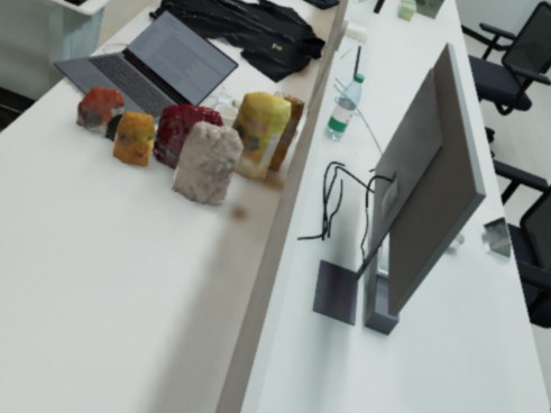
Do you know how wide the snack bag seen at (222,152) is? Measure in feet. 0.4ft.
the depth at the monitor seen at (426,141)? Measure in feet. 3.9ft.
